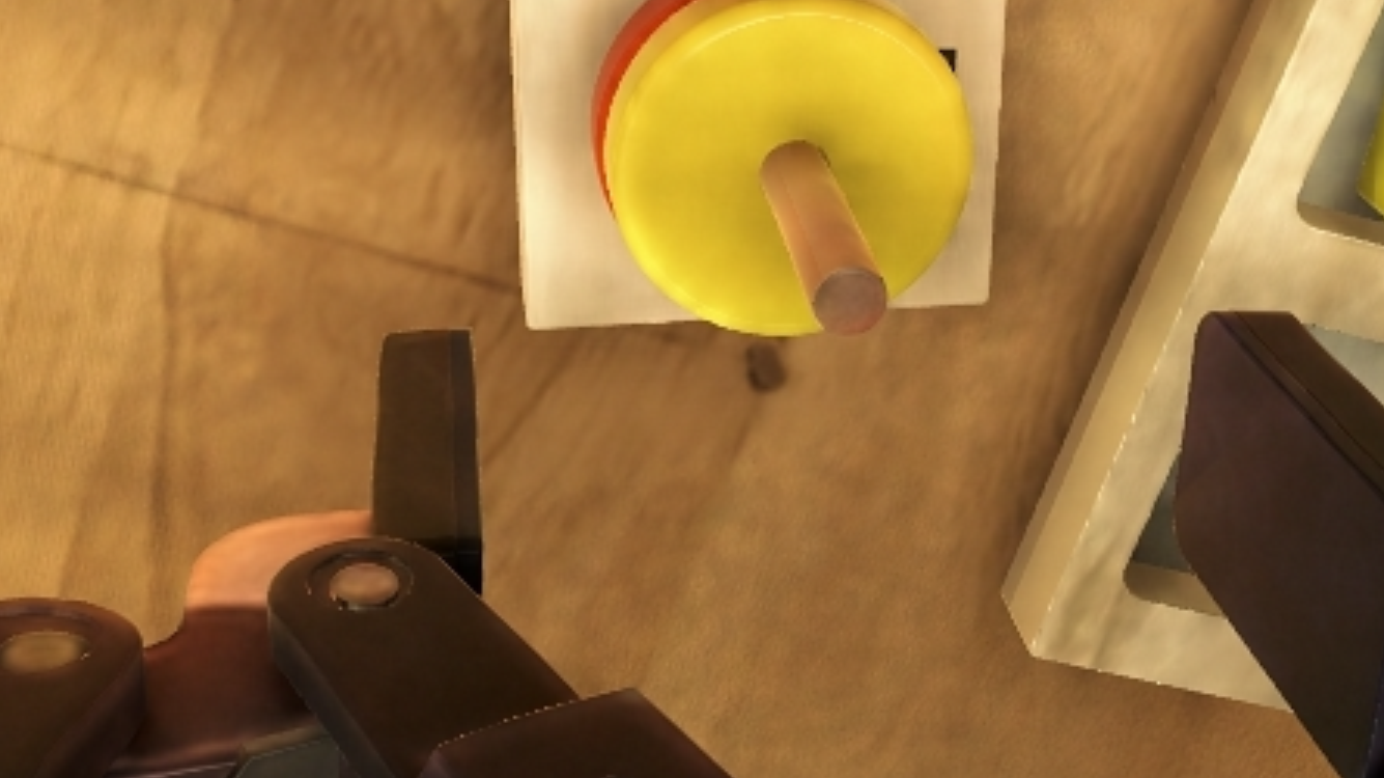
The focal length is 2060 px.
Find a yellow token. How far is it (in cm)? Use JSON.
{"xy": [719, 238], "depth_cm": 20.9}
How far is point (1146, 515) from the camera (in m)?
0.247
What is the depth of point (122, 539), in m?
0.257
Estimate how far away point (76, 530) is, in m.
0.256
